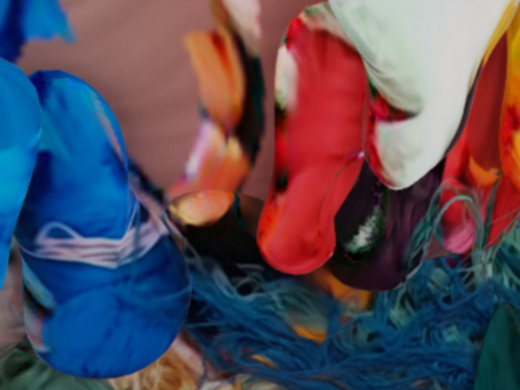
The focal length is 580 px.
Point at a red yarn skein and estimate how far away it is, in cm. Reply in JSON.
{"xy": [325, 145], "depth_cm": 29.1}
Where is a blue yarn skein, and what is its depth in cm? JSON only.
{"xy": [113, 304], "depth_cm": 28.9}
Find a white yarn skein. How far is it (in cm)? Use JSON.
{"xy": [415, 18], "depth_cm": 27.0}
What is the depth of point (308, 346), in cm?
37.2
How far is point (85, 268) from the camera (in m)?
0.277
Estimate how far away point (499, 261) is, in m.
0.490
